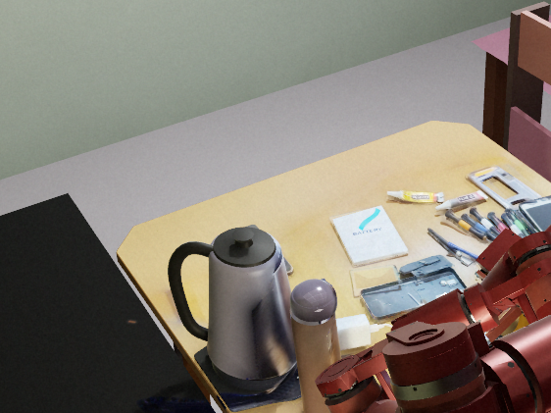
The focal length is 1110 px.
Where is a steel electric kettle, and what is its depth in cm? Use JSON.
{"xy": [234, 325], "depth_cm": 162.4}
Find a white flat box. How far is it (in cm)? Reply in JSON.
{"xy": [372, 225], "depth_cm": 200.2}
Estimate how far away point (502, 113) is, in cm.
332.7
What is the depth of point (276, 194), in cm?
210.8
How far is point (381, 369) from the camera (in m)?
1.343
